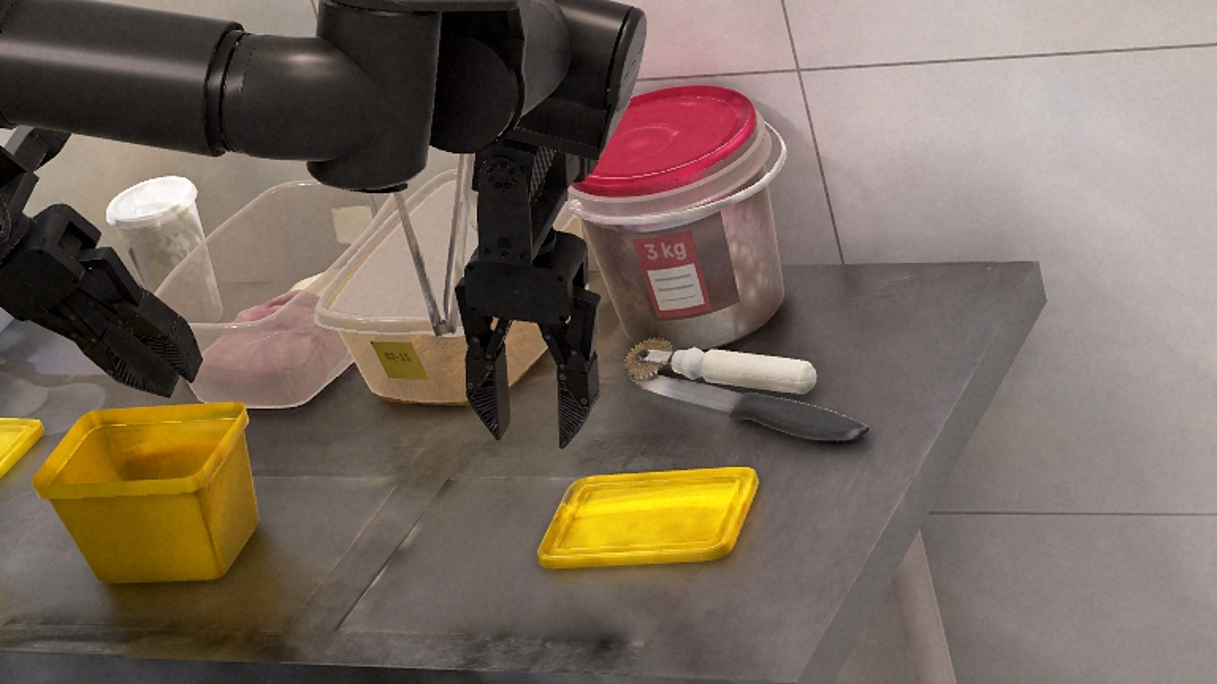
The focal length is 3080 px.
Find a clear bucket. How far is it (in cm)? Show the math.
Position in the image: (669, 257)
Endpoints: (604, 281), (773, 215)
Span in pixels = sqrt((773 - 604)**2 + (281 - 215)**2) = 181 px
True span ~ 15.2 cm
Distance = focal length * true span / span in pixels = 3080 * 15.2 / 181 = 258.7 cm
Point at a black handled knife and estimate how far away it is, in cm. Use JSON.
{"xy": [774, 415], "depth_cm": 243.8}
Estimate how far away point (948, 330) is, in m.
2.512
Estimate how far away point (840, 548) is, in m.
2.272
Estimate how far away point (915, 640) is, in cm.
275.4
